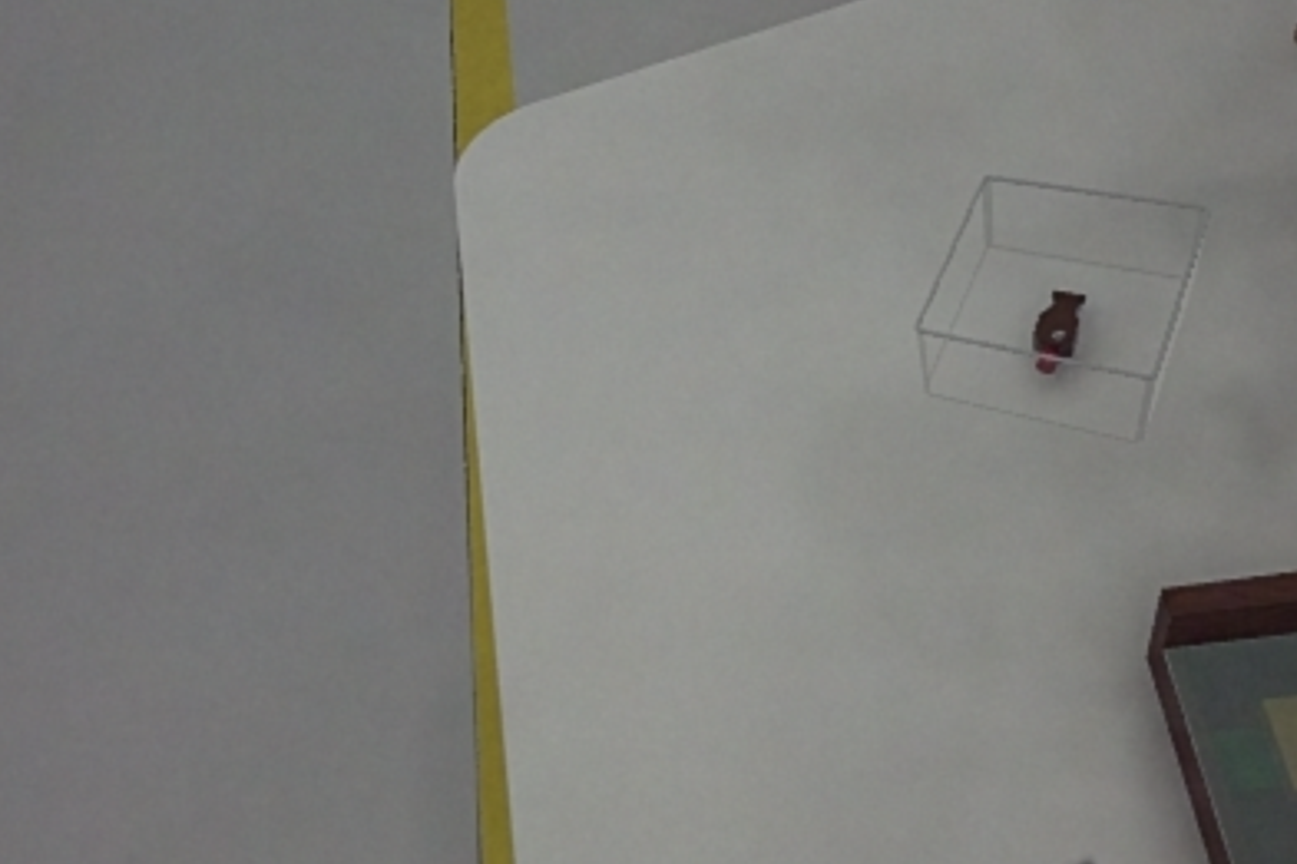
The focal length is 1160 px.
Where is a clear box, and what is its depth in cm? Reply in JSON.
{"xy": [1030, 226], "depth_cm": 50.3}
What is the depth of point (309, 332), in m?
1.612
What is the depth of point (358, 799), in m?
1.179
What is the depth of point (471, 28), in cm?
196.9
